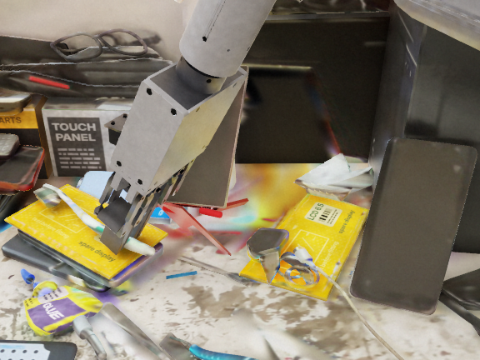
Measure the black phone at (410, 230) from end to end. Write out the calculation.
Actual span ≈ 16.0 cm
Opposite edges: (390, 306), (434, 141)
Span in the image = sqrt((434 - 390)^2 + (306 - 141)^2) = 171 px
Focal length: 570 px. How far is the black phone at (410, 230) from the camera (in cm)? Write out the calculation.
Distance from the camera = focal length * actual span / span in the image = 570 * 16.0 / 171 = 53.3 cm
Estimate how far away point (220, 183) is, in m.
0.60
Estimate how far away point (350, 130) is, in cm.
74.1
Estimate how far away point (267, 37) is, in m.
0.68
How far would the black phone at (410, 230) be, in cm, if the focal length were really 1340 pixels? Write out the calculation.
Distance from the camera = focal length * actual span / span in the image = 1340 * 16.0 / 171 = 125.4 cm
